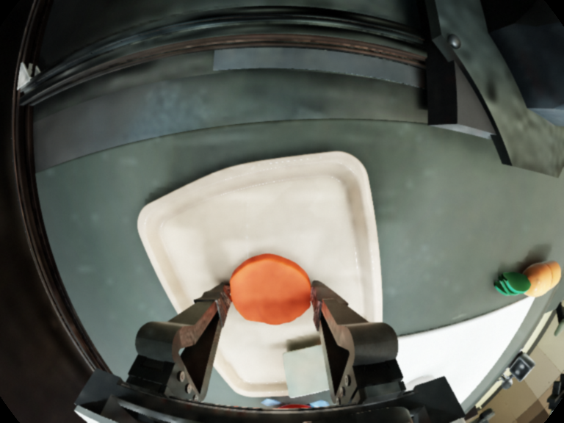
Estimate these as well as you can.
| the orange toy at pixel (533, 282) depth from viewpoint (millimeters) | 136 |
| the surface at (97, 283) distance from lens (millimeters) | 164 |
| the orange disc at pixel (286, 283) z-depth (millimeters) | 144 |
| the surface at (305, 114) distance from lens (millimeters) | 127 |
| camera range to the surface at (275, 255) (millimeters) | 145 |
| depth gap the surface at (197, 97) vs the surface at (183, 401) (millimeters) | 61 |
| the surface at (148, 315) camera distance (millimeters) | 172 |
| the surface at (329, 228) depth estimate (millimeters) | 143 |
